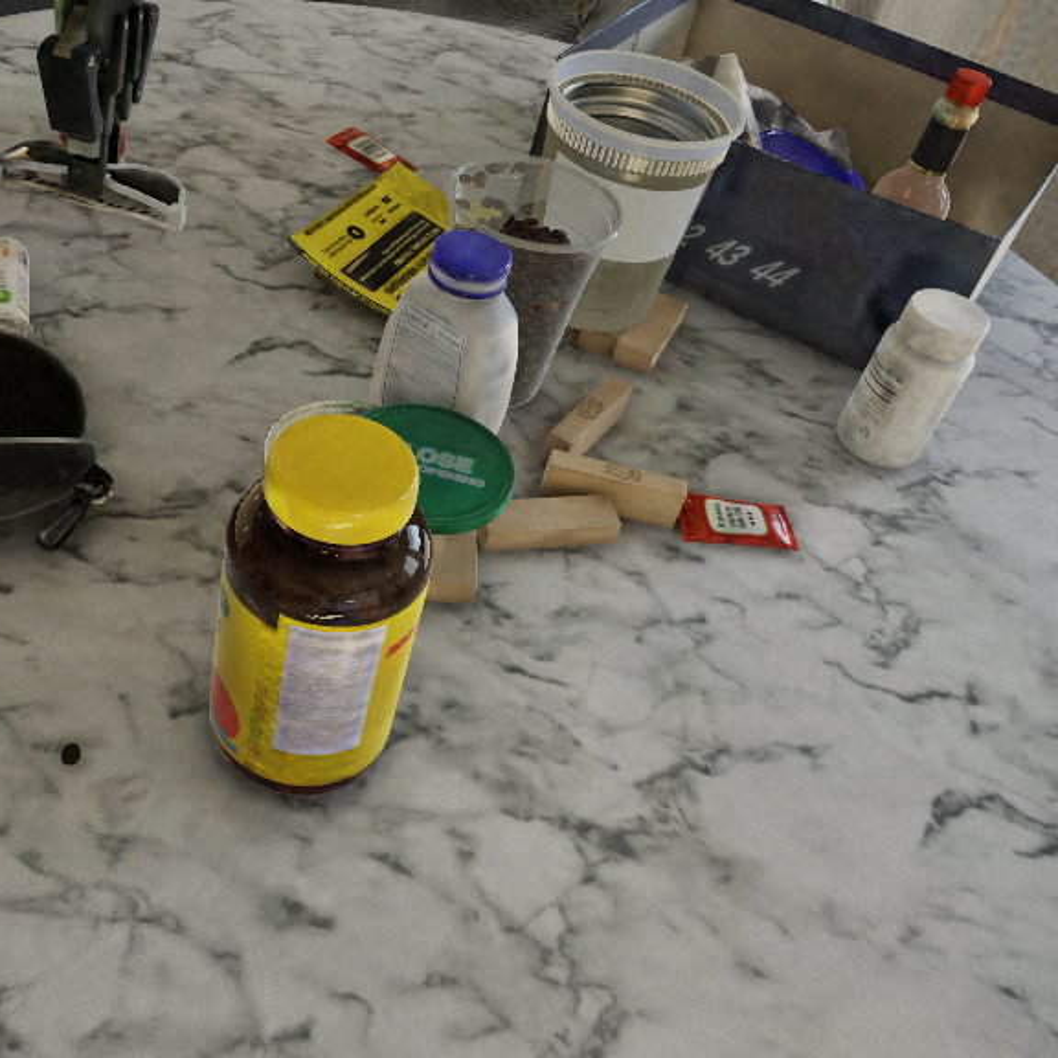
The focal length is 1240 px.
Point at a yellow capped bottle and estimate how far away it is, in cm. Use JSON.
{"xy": [335, 708], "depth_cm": 48.2}
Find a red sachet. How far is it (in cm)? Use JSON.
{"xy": [750, 520], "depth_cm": 68.7}
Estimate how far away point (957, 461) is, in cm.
76.4
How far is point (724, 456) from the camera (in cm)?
73.6
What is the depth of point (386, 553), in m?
0.449
